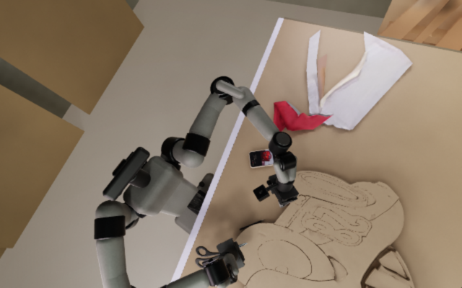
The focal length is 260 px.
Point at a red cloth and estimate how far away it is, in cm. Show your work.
Pixel: (284, 116)
Edges: (273, 116), (331, 116)
Span in the image = 331 − 273 = 58 px
Actual span ≈ 26.5 cm
Depth = focal length × actual span / span in the image = 260 × 26.5 / 58 = 118.8 cm
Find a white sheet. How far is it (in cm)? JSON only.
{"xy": [374, 63], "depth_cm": 128.0}
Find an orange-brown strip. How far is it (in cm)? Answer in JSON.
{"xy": [322, 70], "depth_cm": 131.7}
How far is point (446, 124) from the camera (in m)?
1.12
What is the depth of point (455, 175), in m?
1.04
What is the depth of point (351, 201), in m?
1.05
